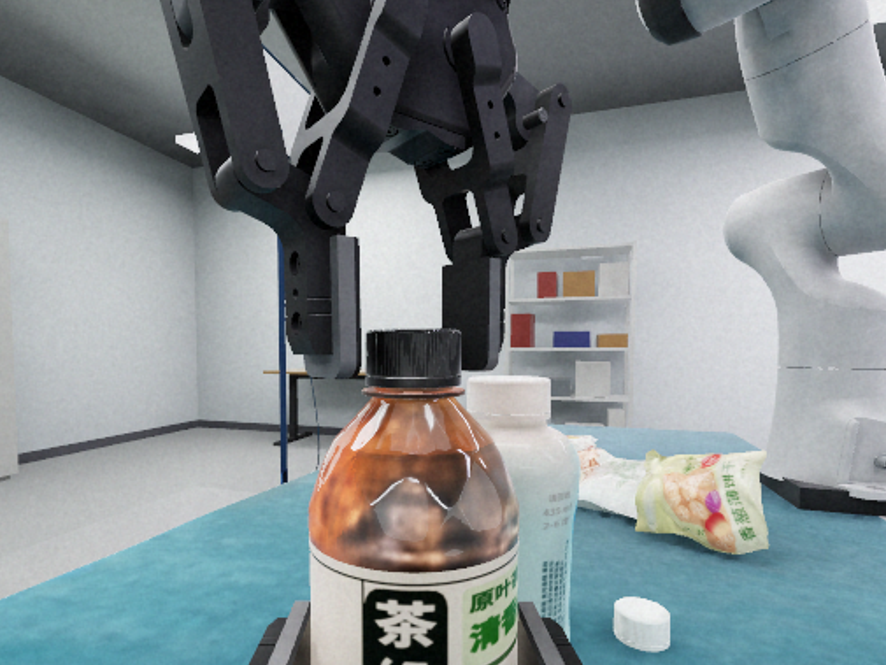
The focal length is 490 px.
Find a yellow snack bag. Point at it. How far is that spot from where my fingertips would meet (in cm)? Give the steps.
Where the fingertips would meet: pixel (413, 629), depth ≈ 16.5 cm
Yellow snack bag: pixel (725, 511), depth ≈ 43.5 cm
Forward = object depth − fingertip depth = 43.5 − 16.5 = 27.0 cm
Right of the fingertips ≈ 28.1 cm
Down from the fingertips ≈ 3.5 cm
Straight-line distance = √(forward² + right² + down²) = √(27.0² + 28.1² + 3.5²) = 39.1 cm
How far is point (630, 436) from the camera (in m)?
1.049
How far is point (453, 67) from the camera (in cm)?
14.7
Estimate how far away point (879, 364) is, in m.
0.560
